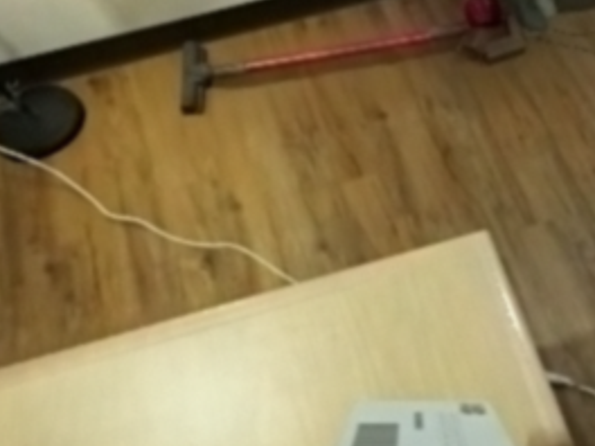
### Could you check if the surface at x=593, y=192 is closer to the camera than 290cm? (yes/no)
Yes

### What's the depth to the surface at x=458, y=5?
Approximately 163cm

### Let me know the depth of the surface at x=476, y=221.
Approximately 124cm

